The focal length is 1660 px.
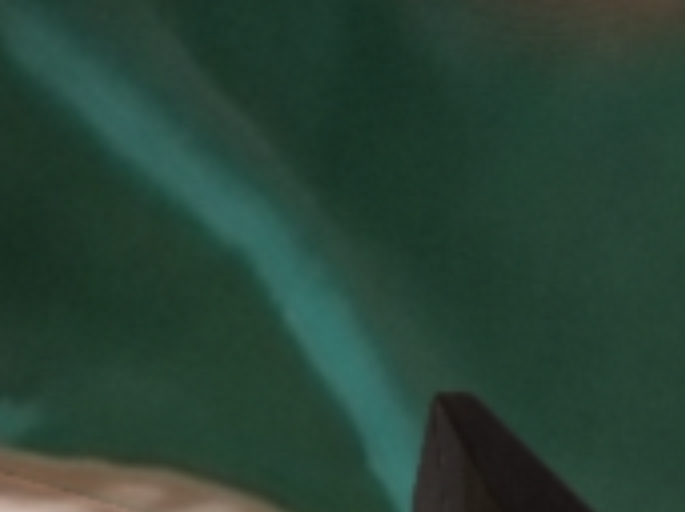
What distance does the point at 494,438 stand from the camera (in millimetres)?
119

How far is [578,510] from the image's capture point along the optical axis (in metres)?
0.109

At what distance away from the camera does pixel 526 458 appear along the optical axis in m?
0.116

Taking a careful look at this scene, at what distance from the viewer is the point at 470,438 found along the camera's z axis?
11.9cm
